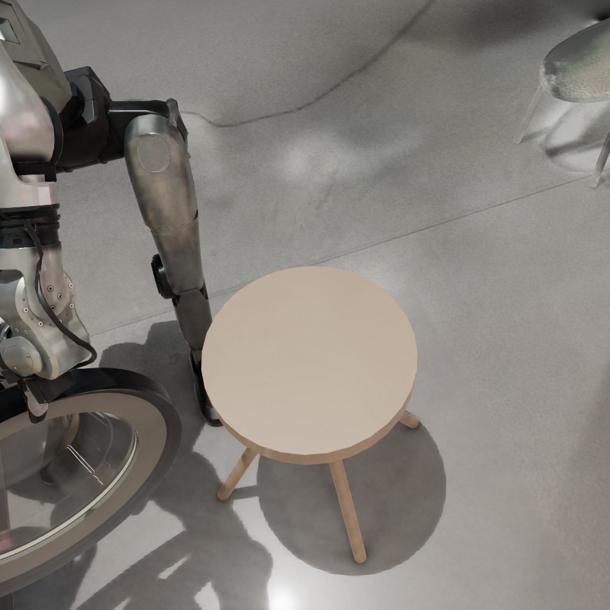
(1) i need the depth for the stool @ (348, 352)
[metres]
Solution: about 1.00 m
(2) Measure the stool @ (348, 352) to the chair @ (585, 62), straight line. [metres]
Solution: about 1.12 m
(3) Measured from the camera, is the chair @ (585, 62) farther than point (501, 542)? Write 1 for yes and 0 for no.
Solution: 1
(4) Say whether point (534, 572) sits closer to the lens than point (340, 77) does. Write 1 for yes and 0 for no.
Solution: 1
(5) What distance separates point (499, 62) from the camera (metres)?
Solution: about 2.12 m
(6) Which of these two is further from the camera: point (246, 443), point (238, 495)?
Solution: point (238, 495)
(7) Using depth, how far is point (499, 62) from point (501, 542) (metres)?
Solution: about 1.55 m
